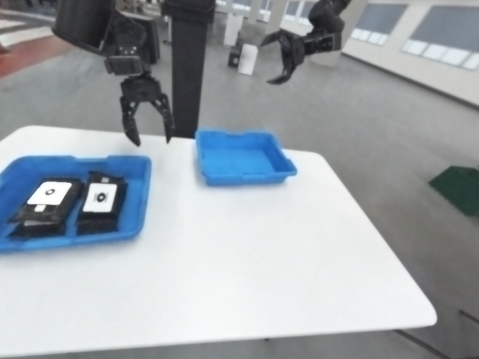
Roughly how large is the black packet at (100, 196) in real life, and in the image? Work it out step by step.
Actual span: about 12.1 cm
Endpoints: (96, 222), (105, 173)
Span in pixels = sqrt((105 - 96)^2 + (222 - 173)^2) = 50 px
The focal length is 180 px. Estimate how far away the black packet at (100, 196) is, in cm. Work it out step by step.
Distance from the camera = focal length * actual span / span in pixels = 180 * 12.1 / 50 = 43.6 cm
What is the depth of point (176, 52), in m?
0.801
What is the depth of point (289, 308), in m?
0.371
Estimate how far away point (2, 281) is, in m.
0.331
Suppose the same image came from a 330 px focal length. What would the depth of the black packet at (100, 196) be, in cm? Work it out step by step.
Distance from the camera = focal length * actual span / span in pixels = 330 * 12.1 / 50 = 79.9 cm
